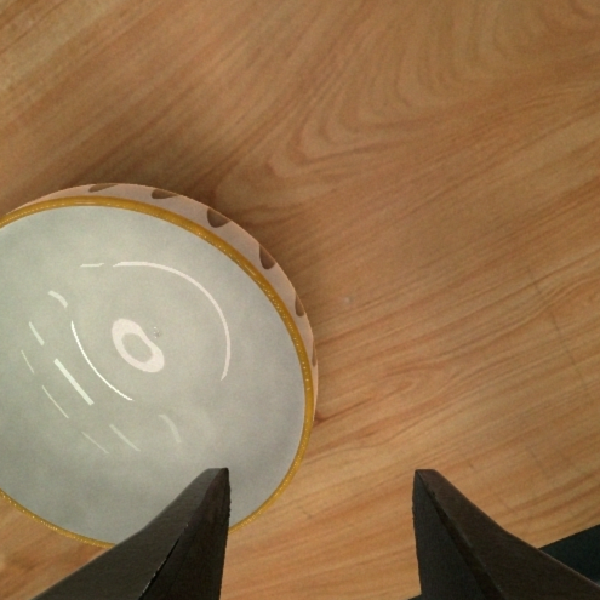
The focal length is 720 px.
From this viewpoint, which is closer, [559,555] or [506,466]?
[506,466]

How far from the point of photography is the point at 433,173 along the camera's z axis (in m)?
0.22

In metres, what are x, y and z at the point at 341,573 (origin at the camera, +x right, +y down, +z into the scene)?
(0.016, 0.107, 0.281)

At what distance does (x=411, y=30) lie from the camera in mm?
205

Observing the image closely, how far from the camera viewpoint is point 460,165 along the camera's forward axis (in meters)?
0.22

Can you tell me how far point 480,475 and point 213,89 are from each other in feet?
0.53

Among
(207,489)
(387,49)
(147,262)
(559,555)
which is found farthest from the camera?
(559,555)

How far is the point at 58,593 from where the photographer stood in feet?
0.29

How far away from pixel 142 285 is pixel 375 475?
10.8 cm

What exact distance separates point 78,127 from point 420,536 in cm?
16.3

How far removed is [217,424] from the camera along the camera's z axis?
24.3 centimetres

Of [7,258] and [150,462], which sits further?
[150,462]

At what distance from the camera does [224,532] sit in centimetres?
14.2

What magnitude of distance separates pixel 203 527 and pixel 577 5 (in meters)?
0.17

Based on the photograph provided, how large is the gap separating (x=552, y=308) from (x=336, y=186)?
8.0 cm

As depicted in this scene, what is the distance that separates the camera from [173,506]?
0.12 metres

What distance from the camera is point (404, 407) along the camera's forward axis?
0.25 meters

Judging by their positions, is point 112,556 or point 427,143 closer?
point 112,556

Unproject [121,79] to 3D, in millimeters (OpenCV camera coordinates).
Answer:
(-54, -67, 220)

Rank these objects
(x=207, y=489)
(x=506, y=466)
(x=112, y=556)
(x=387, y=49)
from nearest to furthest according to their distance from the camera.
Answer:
(x=112, y=556)
(x=207, y=489)
(x=387, y=49)
(x=506, y=466)

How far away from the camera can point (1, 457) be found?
22.5cm

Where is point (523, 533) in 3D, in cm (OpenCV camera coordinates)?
(8.2, 8.6, 26.4)

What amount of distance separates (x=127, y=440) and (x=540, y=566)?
0.18 metres
